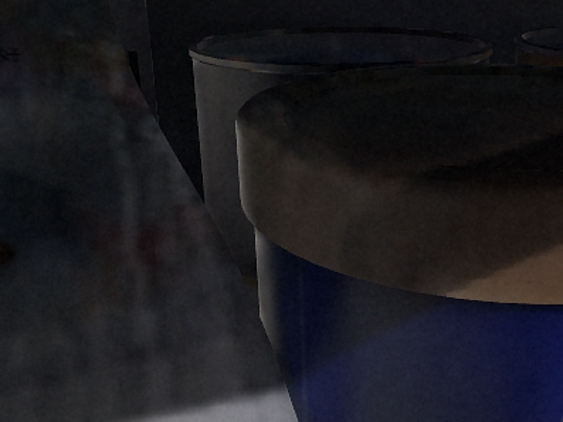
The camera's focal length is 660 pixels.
Prompt: Give me the direct distance from the spot at (558, 181) to the spot at (145, 296). Measure in cm. Number only.
Response: 9.4

Prompt: Give me the range from the camera to the spot at (29, 224). Measure in cm. Number only.
Response: 16.0

Prompt: Work out how far the spot at (80, 364) is from the camera's viewpoint. Measure in cm. Number only.
Response: 14.2

Prompt: Find the depth of the spot at (244, 51). Measure in cm. Number only.
Response: 27.2

